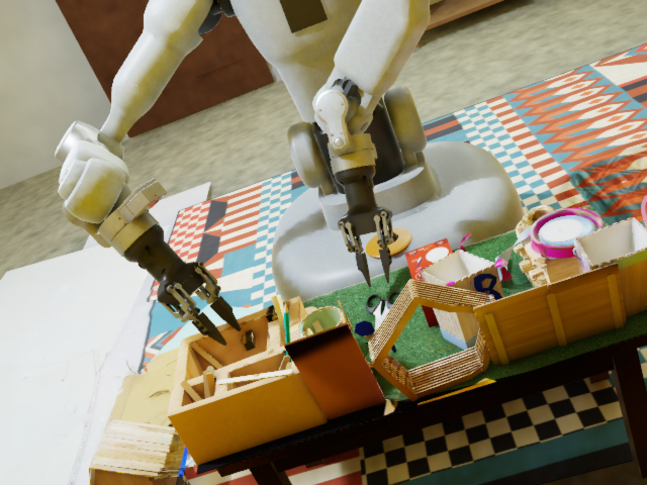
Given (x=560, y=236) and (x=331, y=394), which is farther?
(x=560, y=236)

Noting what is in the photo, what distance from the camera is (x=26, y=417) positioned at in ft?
6.43

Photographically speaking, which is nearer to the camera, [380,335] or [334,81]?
[380,335]

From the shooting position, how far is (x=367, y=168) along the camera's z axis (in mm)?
1243

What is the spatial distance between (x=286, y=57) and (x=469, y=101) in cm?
149.8

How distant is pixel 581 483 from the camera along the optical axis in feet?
3.94

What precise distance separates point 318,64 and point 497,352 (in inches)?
26.09

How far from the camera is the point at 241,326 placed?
1.19m

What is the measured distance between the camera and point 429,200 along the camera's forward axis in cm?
153.5

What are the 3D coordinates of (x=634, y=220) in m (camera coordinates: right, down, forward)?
(0.421, -0.029, 1.008)

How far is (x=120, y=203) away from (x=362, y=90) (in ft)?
1.39

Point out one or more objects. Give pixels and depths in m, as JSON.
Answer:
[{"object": "white stick", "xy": [255, 378], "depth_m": 1.043}, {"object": "pink ribbon spool", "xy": [584, 213], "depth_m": 1.136}]

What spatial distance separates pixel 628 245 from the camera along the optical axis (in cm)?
103.4

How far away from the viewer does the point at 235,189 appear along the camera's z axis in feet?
9.36

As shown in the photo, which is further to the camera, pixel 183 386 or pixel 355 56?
pixel 355 56

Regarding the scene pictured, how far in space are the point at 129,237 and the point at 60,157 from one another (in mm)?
394

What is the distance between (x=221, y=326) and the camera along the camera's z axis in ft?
3.93

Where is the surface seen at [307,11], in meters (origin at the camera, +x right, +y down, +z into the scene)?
(-0.028, -0.416, 1.340)
